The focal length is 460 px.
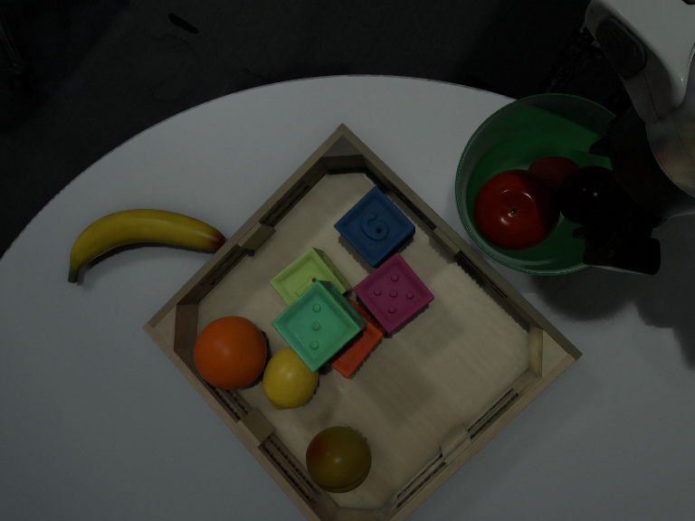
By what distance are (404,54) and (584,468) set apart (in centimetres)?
110.3

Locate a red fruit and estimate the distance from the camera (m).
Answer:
(499,211), 0.394 m

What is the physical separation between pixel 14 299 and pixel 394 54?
3.493ft

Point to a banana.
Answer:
[109, 234]

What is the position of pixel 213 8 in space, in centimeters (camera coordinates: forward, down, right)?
(132.0, -72.8, -38.8)

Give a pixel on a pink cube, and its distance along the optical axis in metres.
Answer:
(403,291), 0.418 metres

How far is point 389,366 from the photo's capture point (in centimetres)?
46.4

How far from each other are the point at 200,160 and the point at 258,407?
0.277m

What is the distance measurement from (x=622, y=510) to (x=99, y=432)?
54.3 centimetres

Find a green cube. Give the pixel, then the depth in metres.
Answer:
(316, 329), 0.370 metres

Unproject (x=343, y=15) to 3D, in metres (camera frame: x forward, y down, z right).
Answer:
(1.267, -0.679, -0.011)

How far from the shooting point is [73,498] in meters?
0.508

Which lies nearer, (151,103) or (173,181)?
(173,181)

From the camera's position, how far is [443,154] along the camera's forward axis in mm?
473

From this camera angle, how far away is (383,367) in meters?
0.465

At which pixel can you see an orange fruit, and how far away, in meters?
[220,349], 0.418 meters

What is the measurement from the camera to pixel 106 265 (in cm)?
51.8

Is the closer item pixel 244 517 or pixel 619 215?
pixel 619 215

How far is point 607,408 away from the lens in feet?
1.439

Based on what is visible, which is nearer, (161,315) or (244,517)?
(161,315)

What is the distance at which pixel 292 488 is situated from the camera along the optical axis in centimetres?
42.2

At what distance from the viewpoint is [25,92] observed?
4.482ft
